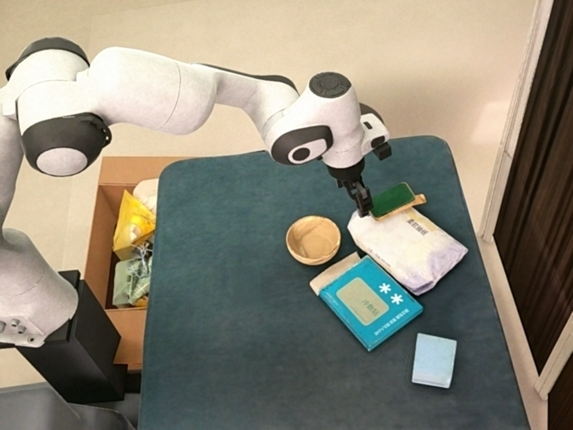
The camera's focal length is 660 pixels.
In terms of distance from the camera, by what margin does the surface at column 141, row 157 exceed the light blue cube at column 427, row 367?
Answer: Approx. 0.93 metres.
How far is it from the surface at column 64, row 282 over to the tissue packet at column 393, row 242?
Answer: Approx. 0.70 metres.
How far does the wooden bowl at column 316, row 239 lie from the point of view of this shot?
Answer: Approx. 1.46 metres.
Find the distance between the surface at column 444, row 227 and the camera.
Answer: Approx. 1.45 metres.
